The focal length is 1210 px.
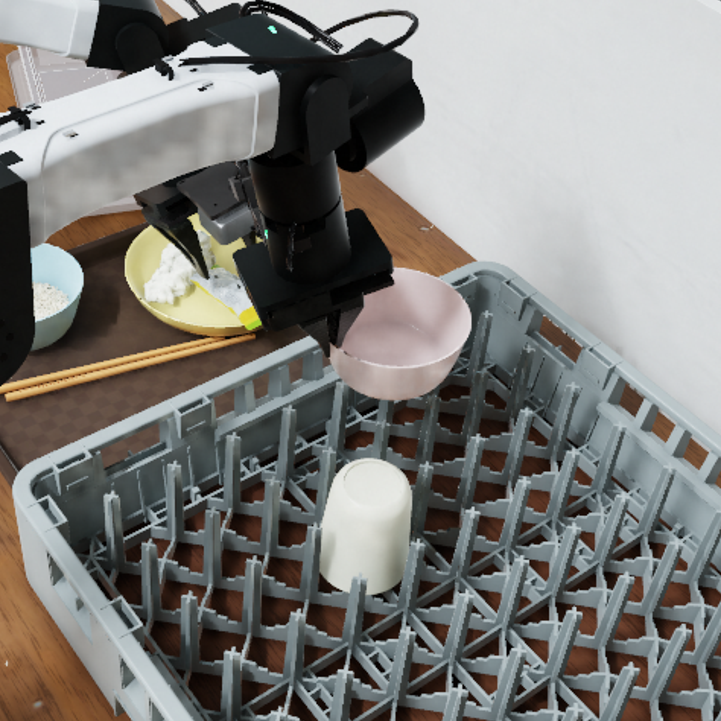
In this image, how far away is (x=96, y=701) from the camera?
2.884ft

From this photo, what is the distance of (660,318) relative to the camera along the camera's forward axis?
1.098 metres

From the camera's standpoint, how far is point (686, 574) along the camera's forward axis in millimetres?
988

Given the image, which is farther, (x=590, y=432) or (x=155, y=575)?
(x=590, y=432)

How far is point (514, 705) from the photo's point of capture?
35.21 inches

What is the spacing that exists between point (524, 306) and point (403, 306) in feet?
0.502

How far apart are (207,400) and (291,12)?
322 mm

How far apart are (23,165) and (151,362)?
21.30 inches

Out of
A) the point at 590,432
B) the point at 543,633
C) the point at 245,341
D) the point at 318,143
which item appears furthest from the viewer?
the point at 245,341

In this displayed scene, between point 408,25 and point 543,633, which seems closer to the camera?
point 543,633

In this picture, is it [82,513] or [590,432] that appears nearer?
[82,513]

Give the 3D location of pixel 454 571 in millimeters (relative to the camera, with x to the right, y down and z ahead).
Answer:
(74, 166, 962)

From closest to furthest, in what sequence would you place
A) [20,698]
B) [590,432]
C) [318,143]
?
1. [318,143]
2. [20,698]
3. [590,432]

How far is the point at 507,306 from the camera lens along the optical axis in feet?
3.646

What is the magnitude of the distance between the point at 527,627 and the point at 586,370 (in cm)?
24.0

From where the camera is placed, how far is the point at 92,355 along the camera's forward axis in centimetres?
112.9

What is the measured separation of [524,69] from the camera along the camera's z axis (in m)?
1.119

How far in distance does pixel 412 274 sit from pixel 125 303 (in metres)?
0.341

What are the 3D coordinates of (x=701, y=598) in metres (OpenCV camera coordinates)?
(0.267, 0.186, 0.960)

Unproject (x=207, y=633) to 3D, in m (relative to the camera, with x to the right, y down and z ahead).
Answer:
(-0.117, 0.209, 0.929)

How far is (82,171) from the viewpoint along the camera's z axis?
24.51 inches

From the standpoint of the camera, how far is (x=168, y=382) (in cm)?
111.2

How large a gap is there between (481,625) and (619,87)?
464 mm
